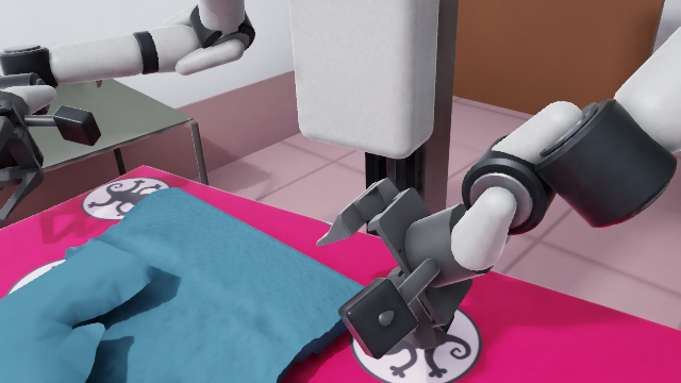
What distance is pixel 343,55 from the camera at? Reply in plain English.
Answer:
The z-distance from the camera to pixel 343,55 is 652mm.
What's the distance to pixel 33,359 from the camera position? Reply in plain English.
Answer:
In this image, the depth of pixel 33,359 is roughly 423mm.
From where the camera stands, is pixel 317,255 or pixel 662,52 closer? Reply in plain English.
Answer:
Of pixel 662,52 and pixel 317,255, the one nearer the lens is pixel 662,52.
